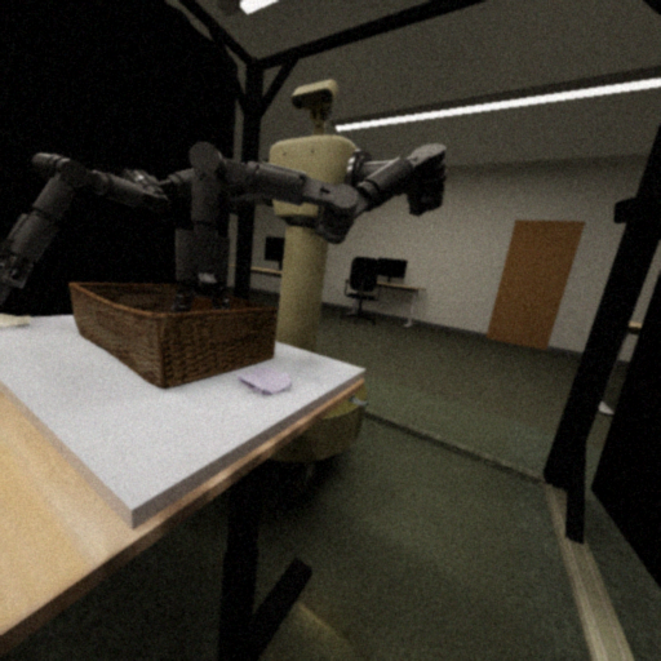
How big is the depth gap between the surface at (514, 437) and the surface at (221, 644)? 114.9 cm.
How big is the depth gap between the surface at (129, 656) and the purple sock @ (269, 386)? 9.4 cm.
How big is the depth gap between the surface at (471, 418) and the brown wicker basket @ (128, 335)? 134.7 cm.
